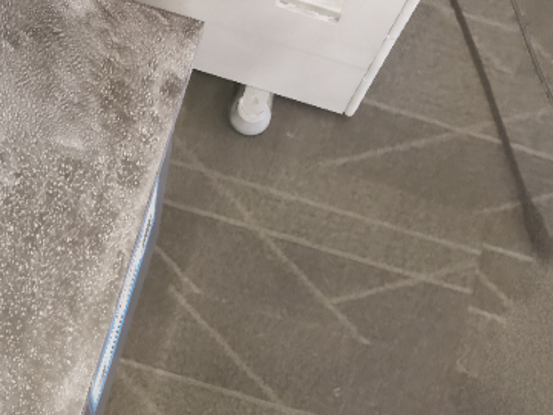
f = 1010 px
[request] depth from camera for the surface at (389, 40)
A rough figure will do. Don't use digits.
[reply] sixty-four inches
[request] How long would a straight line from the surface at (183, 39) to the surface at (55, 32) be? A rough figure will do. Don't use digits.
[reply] five inches
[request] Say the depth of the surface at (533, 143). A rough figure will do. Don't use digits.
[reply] seventy-nine inches
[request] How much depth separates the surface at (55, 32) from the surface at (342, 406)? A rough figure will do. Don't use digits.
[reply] thirty-one inches
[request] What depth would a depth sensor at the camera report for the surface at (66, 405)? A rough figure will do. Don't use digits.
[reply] thirty-six inches
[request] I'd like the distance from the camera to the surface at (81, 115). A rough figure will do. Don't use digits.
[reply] thirty-nine inches
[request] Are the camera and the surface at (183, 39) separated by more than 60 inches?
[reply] no
